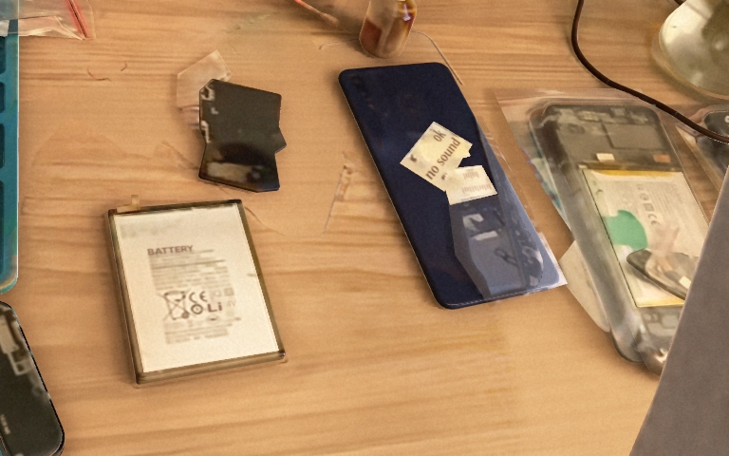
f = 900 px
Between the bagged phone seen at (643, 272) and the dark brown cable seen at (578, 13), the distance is 205 millimeters.
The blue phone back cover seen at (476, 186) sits 461 millimeters from the camera.
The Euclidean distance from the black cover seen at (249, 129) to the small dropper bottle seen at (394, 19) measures 104 millimeters.
